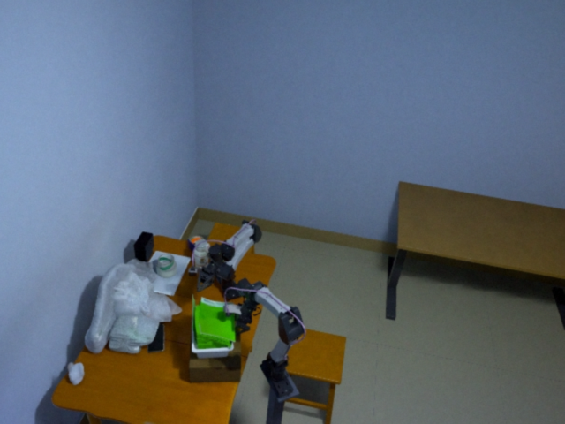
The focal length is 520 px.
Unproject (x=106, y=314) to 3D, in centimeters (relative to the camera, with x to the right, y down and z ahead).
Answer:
(-81.8, 47.3, 241.4)

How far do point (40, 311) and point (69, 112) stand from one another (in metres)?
0.854

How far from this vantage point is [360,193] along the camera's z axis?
4019mm

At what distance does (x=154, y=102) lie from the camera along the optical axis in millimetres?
3076

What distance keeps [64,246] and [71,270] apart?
0.551ft

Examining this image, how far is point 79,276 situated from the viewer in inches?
99.48

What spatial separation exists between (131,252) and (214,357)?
3.535 ft

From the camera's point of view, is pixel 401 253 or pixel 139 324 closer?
pixel 139 324

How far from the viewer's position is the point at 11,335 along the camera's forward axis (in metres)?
2.049

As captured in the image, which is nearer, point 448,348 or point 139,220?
point 139,220

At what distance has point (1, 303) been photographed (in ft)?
6.378

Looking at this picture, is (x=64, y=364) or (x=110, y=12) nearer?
(x=110, y=12)

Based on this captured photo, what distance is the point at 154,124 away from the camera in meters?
3.138

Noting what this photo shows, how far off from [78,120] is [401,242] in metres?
2.028

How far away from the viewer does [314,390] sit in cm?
323.0

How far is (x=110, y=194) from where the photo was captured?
2.706 m

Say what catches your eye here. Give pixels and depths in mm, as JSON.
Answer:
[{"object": "folded bubble wrap bags", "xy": [122, 340], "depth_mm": 2416}, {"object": "small black speaker", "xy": [143, 246], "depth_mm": 2851}, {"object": "green mailer bag", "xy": [208, 317], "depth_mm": 2346}]

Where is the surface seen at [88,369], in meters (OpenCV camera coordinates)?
(-0.882, 0.717, 2.365)
